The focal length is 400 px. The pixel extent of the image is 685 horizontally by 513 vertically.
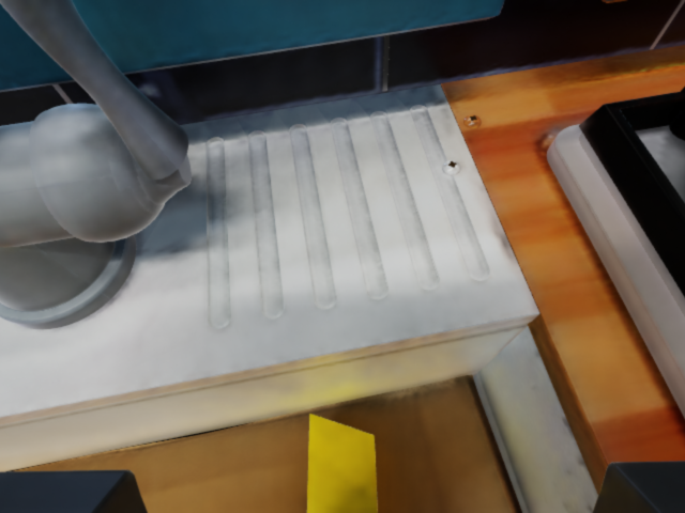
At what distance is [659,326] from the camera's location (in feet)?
0.378

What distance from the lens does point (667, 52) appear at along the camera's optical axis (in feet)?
0.616

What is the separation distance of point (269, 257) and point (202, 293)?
2.6 centimetres

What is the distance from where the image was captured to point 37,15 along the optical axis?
7.0 cm

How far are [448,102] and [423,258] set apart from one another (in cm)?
8.1

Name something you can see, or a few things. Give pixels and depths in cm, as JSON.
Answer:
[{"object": "yellow block", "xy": [341, 449], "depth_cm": 16.3}]

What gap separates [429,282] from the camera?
14.1cm

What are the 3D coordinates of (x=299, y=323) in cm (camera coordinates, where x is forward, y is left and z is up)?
(13.6, 1.4, -2.3)

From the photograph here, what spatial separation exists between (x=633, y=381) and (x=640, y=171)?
66 millimetres

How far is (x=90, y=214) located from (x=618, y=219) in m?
0.156

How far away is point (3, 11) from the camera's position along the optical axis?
105 millimetres

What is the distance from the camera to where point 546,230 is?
0.146 meters

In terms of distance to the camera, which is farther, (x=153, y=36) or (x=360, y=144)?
(x=360, y=144)

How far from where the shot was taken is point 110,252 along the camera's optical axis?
142 mm

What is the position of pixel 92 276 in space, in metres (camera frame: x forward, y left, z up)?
(0.136, 0.083, -0.007)

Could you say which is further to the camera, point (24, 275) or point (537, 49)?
point (537, 49)

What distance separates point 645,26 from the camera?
0.178 meters

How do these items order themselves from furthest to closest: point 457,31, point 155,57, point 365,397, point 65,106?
point 365,397 > point 457,31 > point 155,57 > point 65,106
